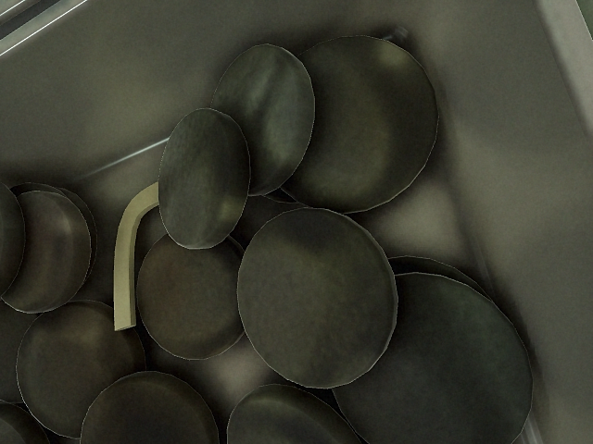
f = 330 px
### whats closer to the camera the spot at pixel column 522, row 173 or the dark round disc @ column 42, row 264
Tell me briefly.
Closer: the spot at pixel column 522, row 173

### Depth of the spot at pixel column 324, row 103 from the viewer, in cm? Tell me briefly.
9.9 centimeters or so.

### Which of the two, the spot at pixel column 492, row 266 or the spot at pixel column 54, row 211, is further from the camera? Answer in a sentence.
The spot at pixel column 54, row 211 lies farther out.

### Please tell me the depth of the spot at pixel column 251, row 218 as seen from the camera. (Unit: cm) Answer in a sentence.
It's about 12.1 centimeters away.

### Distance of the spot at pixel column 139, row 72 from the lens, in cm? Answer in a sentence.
I'd estimate 10.2 centimeters.

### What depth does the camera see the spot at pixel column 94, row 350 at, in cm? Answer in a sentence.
Its depth is about 12.4 centimeters.

